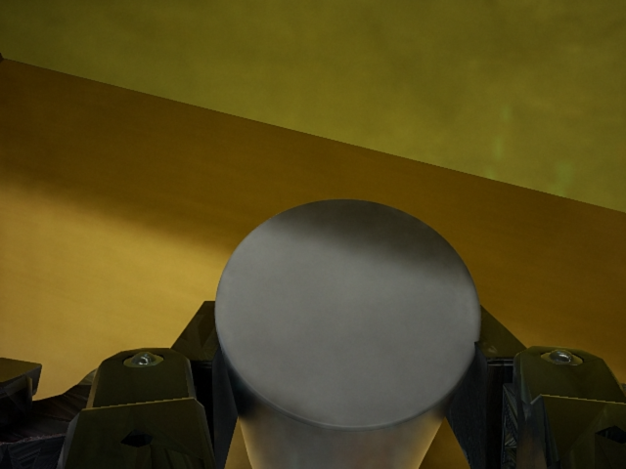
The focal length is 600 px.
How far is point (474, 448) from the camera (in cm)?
9.3
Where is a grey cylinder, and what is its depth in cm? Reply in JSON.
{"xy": [382, 339], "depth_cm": 9.3}
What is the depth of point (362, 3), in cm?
17.5
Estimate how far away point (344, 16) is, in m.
0.180
